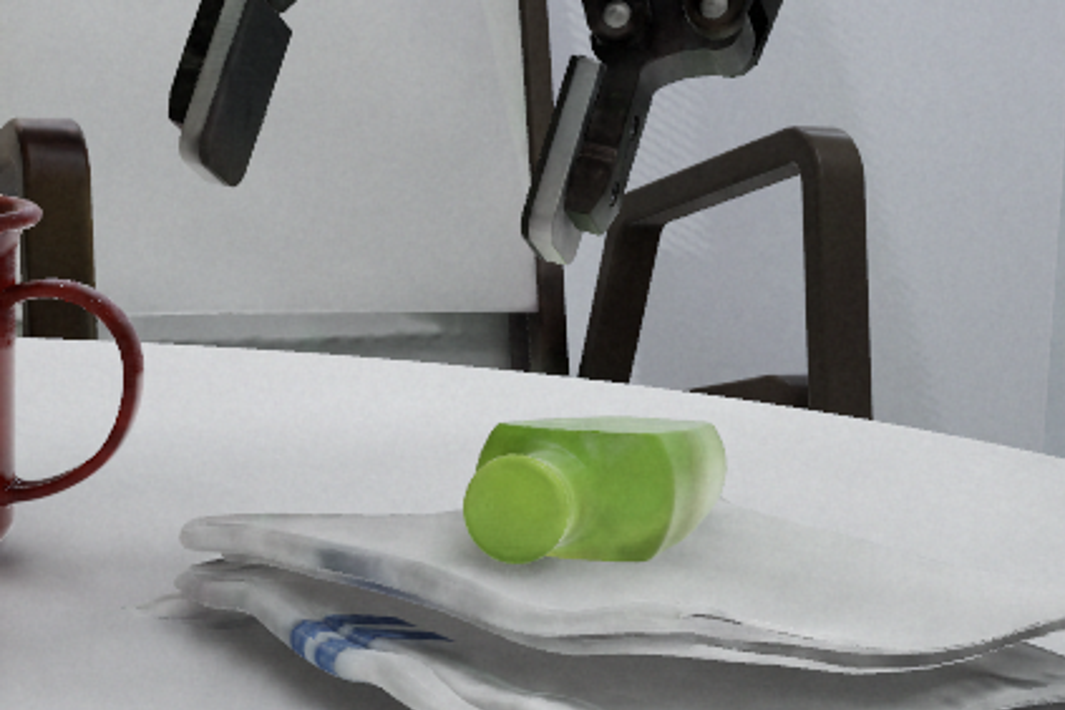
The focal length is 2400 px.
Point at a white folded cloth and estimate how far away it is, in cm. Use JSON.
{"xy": [839, 633], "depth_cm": 44.1}
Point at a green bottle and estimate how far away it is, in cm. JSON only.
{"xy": [592, 459], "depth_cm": 48.9}
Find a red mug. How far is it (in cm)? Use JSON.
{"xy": [69, 290], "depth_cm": 55.6}
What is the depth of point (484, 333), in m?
1.869
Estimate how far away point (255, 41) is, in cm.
47.9
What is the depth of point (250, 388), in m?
0.813
